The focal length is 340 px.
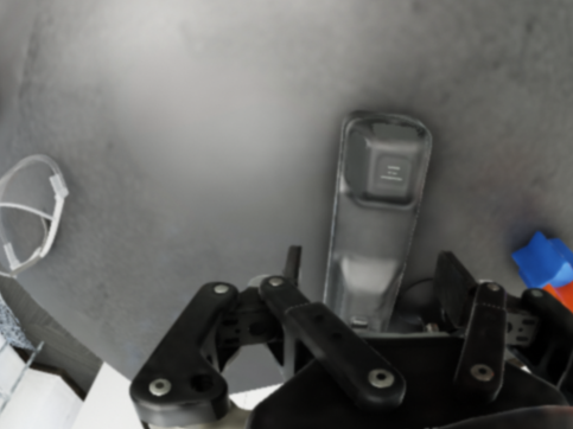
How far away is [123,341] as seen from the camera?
0.307 meters

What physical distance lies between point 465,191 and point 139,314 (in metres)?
0.277

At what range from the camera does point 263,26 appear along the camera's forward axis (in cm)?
15.4

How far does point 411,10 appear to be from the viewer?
0.140m

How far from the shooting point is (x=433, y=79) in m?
0.157

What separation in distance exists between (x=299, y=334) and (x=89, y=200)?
0.202 m

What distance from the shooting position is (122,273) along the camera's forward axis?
254 millimetres

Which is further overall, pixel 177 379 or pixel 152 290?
pixel 152 290

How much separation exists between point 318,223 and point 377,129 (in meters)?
0.076

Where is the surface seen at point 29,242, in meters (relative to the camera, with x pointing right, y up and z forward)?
(-0.239, -0.026, 0.254)

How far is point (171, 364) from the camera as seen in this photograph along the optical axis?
0.076m

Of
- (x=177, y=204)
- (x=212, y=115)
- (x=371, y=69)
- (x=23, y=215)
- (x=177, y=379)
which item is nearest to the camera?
(x=177, y=379)

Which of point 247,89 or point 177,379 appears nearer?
point 177,379

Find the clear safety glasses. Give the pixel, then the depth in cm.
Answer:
[20, 185], 18.1 cm

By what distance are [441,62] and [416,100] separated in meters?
0.025

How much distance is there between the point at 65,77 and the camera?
17.6 centimetres

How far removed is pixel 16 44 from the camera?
164 millimetres

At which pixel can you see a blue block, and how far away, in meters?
(535, 269), 0.178 meters

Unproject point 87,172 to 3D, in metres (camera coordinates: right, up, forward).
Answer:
(-0.139, 0.029, 0.209)
